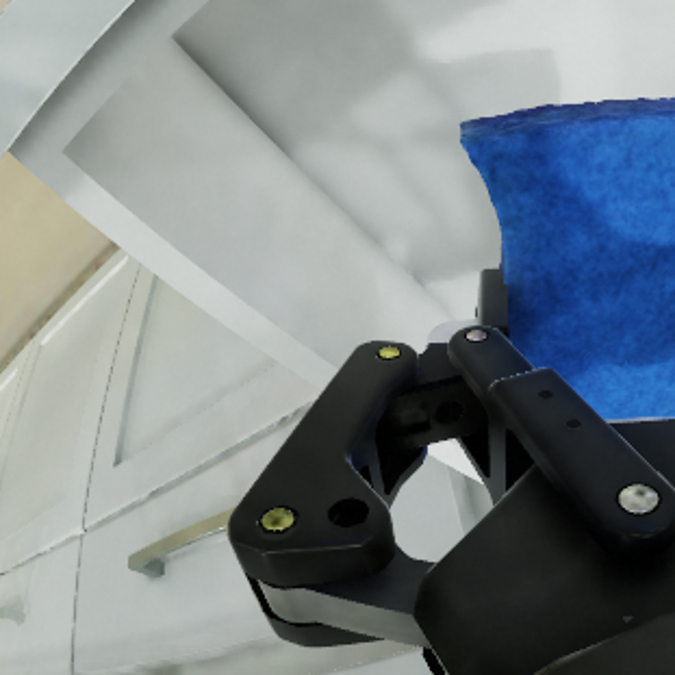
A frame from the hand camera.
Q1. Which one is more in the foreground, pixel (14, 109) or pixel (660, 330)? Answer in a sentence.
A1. When pixel (14, 109) and pixel (660, 330) are compared by distance to the camera, the closer is pixel (14, 109).

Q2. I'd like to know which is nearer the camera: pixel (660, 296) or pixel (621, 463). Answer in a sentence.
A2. For pixel (660, 296) versus pixel (621, 463), closer to the camera is pixel (621, 463).

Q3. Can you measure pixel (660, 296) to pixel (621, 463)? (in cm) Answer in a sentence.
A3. Pixel (621, 463) lies at a distance from pixel (660, 296) of about 8.0 cm.

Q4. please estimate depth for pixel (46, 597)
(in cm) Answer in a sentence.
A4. The estimated depth of pixel (46, 597) from the camera is 61.0 cm.

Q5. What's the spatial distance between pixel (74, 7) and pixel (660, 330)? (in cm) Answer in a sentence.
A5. The segment joining pixel (74, 7) and pixel (660, 330) has a length of 15.5 cm.

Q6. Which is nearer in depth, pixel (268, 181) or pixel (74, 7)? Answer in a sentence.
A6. Comparing pixel (268, 181) and pixel (74, 7), the smaller distance from the camera belongs to pixel (74, 7).

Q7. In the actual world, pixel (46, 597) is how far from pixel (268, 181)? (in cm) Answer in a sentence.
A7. As the crow flies, pixel (46, 597) to pixel (268, 181) is 63.2 cm.

